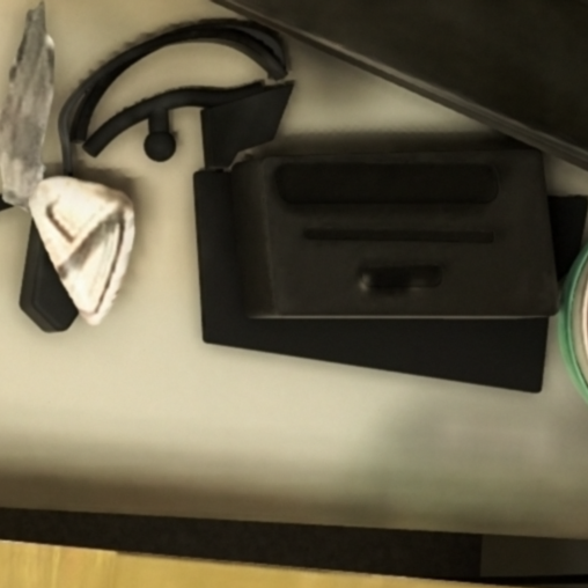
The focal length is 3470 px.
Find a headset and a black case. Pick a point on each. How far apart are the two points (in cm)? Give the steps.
Headset: at (234, 124), depth ≈ 202.9 cm
Black case: at (482, 254), depth ≈ 203.2 cm
Difference in the image plane ≈ 16.4 cm
Depth difference = 203.2 - 202.9 = 0.3 cm
Straight-line distance = √(difference in the image plane² + depth difference²) = √(16.4² + 0.3²) = 16.4 cm
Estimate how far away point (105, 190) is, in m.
1.969
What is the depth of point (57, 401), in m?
2.001
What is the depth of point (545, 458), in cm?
211.0
